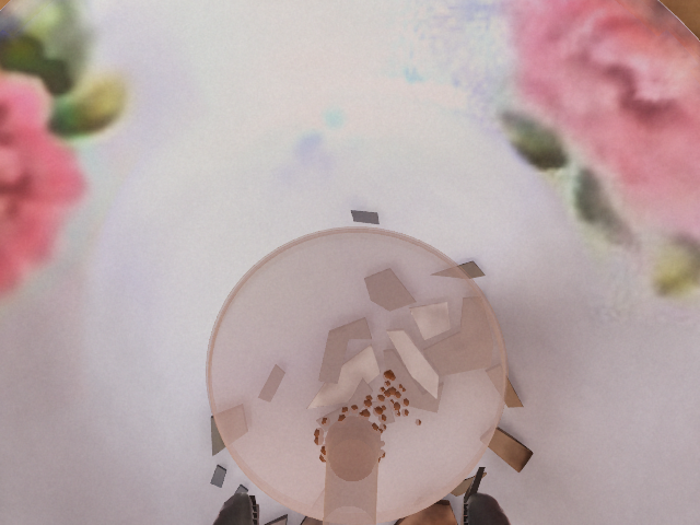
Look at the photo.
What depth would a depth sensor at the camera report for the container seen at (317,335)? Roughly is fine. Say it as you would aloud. Sixteen centimetres.
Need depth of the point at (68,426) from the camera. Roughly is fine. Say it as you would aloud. Nineteen centimetres.
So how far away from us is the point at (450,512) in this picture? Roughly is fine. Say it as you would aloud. Nineteen centimetres.
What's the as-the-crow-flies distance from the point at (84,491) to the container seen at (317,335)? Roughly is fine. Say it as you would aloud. Eight centimetres.
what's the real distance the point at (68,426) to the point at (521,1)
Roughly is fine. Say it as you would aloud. Fourteen centimetres.
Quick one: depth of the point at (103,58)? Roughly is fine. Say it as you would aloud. Sixteen centimetres.
